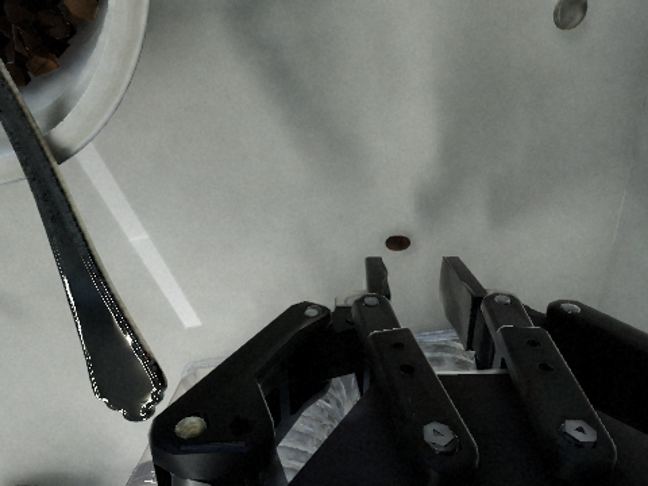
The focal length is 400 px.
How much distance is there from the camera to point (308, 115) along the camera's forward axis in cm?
16.5

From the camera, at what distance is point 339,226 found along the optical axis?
0.642 ft

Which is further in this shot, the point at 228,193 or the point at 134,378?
the point at 228,193

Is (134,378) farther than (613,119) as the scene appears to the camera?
No

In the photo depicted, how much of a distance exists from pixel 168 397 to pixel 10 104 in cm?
22.4

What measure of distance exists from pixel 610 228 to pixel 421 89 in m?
0.122

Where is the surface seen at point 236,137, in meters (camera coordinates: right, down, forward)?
(-0.036, -0.044, 0.171)

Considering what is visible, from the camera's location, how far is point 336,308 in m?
0.131

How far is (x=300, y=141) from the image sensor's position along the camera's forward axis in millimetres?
171

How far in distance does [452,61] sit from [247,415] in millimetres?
140

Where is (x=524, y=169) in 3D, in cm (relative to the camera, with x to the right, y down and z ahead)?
(9.0, -3.3, 17.4)

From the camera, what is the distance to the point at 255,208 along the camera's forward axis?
19.2 centimetres

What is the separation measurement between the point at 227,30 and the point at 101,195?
96mm

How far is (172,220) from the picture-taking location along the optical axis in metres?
0.197

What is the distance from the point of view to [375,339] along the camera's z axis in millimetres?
98

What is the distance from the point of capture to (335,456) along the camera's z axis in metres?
0.076

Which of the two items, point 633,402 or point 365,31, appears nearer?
point 633,402
